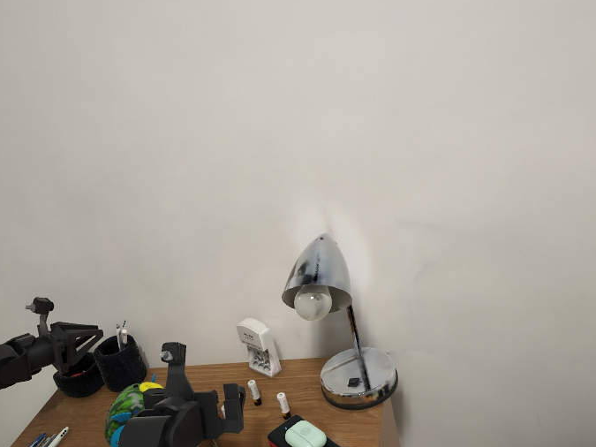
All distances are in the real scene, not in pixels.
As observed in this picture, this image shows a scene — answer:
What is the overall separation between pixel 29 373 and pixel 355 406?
22.93 inches

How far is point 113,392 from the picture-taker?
1206 millimetres

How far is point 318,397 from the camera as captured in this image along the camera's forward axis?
3.435ft

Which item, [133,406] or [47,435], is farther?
[47,435]

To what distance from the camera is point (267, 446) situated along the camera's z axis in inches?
38.03

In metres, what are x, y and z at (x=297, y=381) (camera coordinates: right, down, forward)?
(-0.002, 0.297, 1.104)

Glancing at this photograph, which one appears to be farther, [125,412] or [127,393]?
[127,393]

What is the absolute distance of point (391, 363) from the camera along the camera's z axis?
103.7 centimetres

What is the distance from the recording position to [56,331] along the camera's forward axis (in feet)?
3.603

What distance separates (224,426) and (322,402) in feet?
0.869

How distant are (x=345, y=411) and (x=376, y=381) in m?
0.073

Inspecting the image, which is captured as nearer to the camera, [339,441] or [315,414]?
[339,441]

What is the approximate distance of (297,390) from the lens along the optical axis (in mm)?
1080

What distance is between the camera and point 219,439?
100.8 centimetres

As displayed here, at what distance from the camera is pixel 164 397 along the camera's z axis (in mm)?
816

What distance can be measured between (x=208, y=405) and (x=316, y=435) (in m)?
0.187

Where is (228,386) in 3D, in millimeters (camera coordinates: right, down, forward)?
(-98, 229, 823)

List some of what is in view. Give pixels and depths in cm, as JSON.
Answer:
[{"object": "pale green earbud case", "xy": [302, 430], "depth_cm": 90.0}, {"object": "chrome desk lamp", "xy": [315, 277], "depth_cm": 85.4}, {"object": "white battery charger", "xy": [261, 344], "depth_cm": 110.0}]
